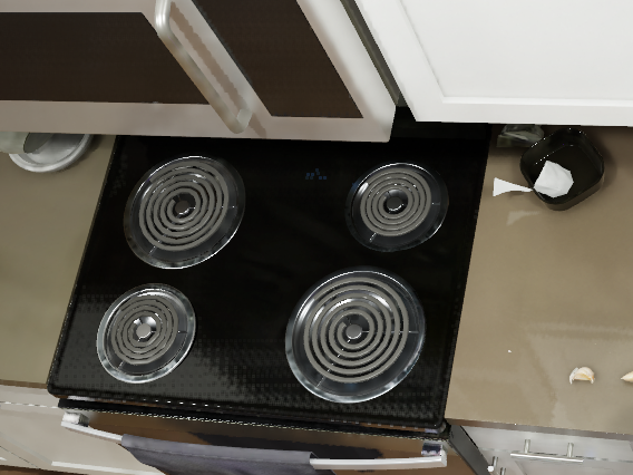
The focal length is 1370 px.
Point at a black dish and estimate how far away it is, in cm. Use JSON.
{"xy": [583, 164], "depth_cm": 244.3}
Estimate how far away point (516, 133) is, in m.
2.449
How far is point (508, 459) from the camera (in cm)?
252.9
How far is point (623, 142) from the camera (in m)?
2.449
